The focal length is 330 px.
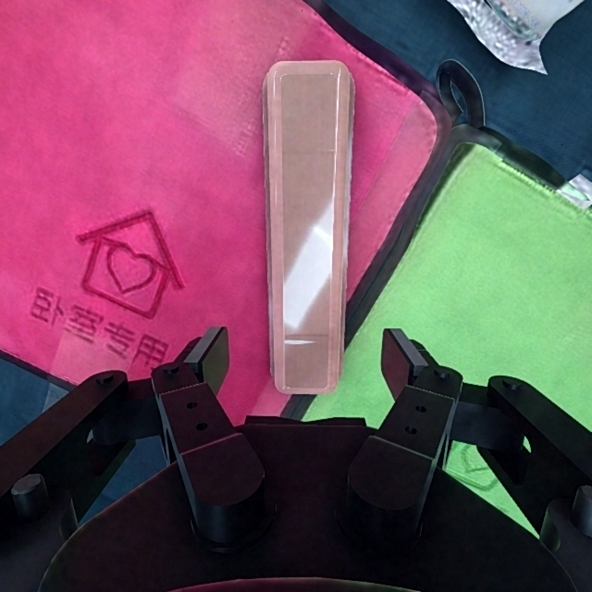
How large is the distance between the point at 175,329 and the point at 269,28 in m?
0.20

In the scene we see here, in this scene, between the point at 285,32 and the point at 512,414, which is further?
the point at 285,32

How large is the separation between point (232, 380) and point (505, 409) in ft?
0.63

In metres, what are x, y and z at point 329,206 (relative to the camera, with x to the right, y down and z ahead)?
(0.019, -0.049, 0.183)

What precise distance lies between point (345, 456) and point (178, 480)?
0.04m

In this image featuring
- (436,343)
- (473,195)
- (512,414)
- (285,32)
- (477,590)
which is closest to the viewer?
(477,590)

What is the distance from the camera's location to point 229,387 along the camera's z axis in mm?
251

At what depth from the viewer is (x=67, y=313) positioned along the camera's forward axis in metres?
0.24

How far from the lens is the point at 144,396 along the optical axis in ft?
0.33

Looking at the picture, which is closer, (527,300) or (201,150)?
(201,150)

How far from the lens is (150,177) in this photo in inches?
8.19

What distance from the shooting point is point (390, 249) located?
0.715 feet

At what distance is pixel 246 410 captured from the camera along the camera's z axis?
256 millimetres

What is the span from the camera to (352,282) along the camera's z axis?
22.3cm

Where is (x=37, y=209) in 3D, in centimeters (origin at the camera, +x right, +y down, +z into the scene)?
(-16.9, -5.7, 21.6)

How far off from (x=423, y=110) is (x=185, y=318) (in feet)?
0.66

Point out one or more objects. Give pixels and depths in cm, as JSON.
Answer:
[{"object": "pale pink pencil case", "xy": [309, 353], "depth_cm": 21.0}]

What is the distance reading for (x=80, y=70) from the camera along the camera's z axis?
0.19 m
